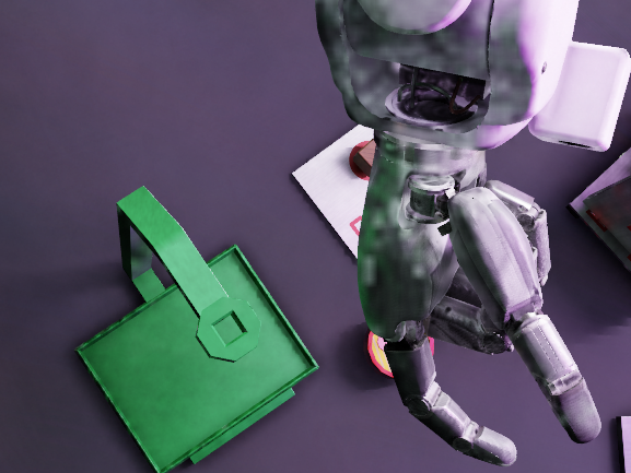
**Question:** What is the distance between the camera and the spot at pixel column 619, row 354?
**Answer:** Approximately 785 mm.

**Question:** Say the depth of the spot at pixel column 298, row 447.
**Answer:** Approximately 735 mm.

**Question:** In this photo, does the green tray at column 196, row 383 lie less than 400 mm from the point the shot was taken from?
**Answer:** No.

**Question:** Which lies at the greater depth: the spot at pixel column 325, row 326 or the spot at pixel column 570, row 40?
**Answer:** The spot at pixel column 325, row 326.

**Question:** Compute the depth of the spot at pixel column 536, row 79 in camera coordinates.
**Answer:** Approximately 458 mm.

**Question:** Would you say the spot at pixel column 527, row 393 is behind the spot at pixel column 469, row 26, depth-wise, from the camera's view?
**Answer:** Yes.

